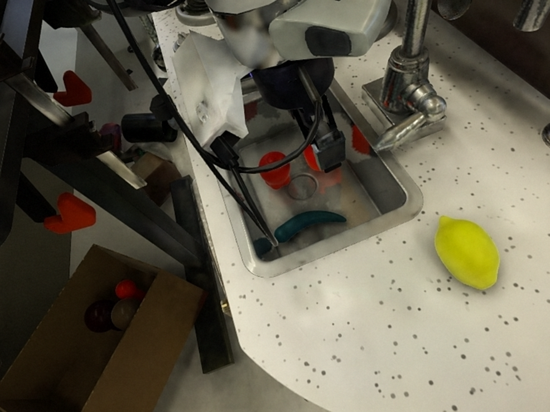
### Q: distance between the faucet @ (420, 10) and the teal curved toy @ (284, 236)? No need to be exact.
25 centimeters

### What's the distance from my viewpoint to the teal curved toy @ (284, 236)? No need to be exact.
37 centimeters

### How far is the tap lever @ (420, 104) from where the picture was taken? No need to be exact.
31 centimeters

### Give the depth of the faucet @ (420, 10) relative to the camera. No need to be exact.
26 centimeters

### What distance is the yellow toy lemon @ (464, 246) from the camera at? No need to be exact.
25 centimeters

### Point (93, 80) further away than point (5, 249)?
yep

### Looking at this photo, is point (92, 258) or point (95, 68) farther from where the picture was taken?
point (95, 68)

